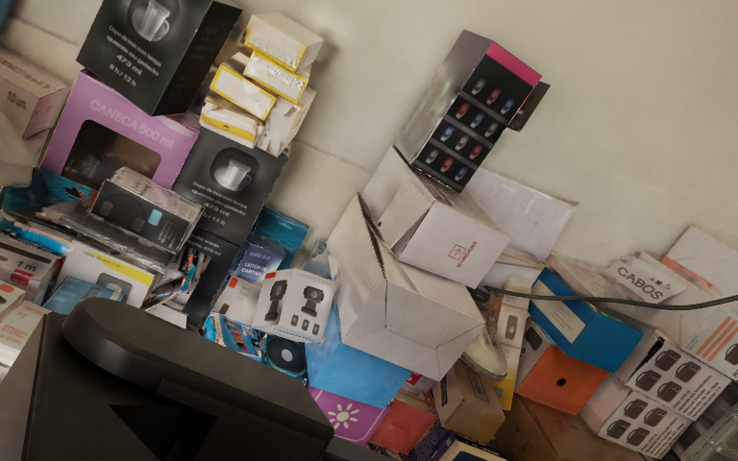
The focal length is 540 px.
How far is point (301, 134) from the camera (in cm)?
88.6
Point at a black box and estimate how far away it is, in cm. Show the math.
Position in the image: (481, 76)
Opposite edges: (422, 172), (505, 49)
Size in pixels = √((505 - 422)² + (172 - 49)²) = 148 px
Actual size ≈ 20.3 cm
Distance = focal length · actual size / size in pixels = 540 · 20.3 / 148 = 74.1 cm
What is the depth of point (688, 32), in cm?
90.8
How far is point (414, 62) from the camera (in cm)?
86.3
